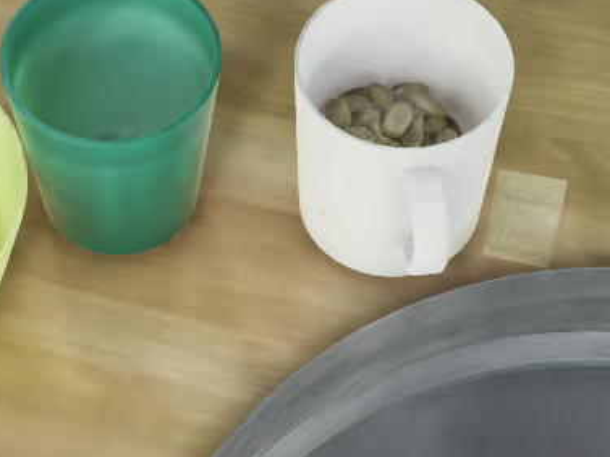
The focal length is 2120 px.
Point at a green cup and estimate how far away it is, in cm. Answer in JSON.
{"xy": [130, 106], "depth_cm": 78.7}
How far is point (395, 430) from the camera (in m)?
0.725
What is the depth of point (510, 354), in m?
0.734
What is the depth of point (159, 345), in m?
0.751
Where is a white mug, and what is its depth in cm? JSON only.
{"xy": [452, 33], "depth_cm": 73.7}
